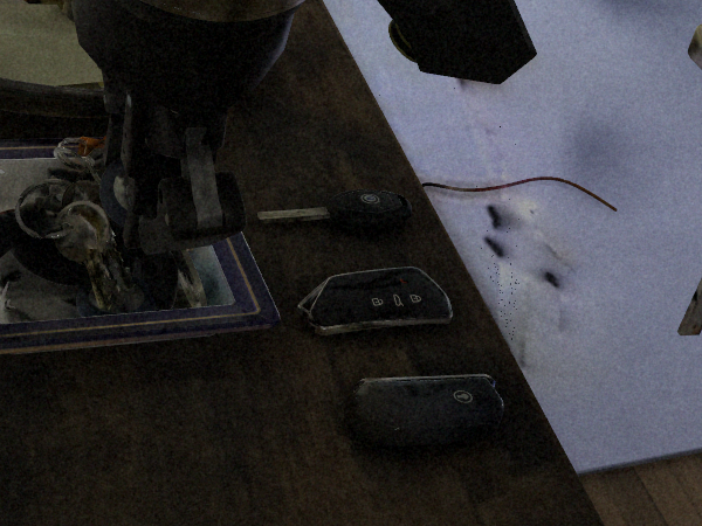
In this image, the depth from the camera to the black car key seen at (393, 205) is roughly 65.0cm.
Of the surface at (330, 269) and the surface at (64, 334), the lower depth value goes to the surface at (64, 334).
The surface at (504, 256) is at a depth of 198.2cm.
